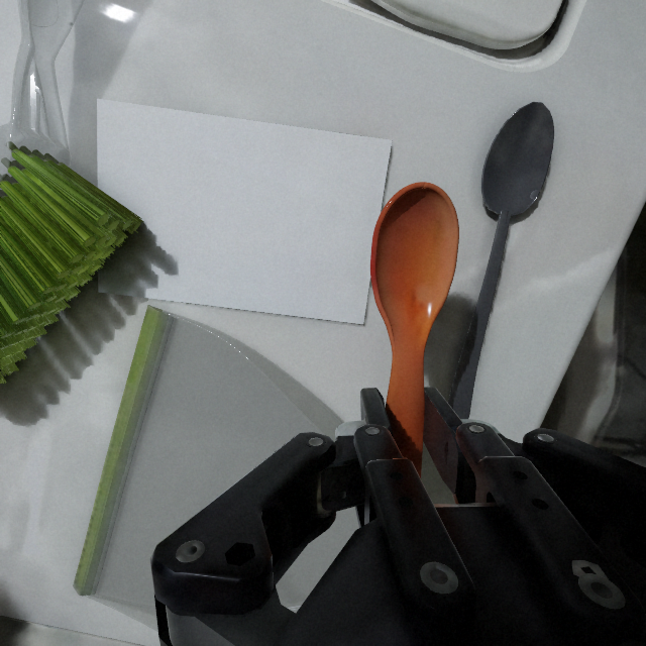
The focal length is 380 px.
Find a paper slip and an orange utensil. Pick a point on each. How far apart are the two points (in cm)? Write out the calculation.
Paper slip: pixel (295, 203), depth ~ 20.2 cm
Orange utensil: pixel (425, 267), depth ~ 15.0 cm
Difference in the image plane ~ 7.0 cm
Depth difference = 20.2 - 15.0 = 5.2 cm
Distance = sqrt(difference in the image plane**2 + depth difference**2) = sqrt(7.0**2 + 5.2**2) = 8.7 cm
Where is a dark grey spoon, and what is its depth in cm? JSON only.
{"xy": [533, 134], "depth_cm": 19.0}
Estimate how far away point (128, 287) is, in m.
0.211
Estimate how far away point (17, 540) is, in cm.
25.0
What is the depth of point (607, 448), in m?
1.249
